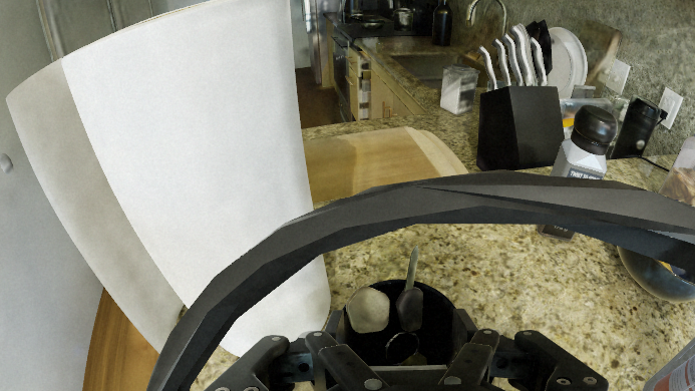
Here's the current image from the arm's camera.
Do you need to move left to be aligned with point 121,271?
Yep

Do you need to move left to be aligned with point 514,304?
Nope

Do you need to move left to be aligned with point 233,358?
Yep

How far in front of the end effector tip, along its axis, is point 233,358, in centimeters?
Approximately 7.8 centimeters

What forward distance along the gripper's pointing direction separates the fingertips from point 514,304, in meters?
Approximately 0.130 meters

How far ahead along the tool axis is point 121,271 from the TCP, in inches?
Approximately 1.0 inches

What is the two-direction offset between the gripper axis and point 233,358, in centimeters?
Left 15.4 centimeters, then down 7.4 centimeters

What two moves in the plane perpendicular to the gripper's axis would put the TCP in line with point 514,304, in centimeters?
Right 13.2 centimeters, then down 3.4 centimeters

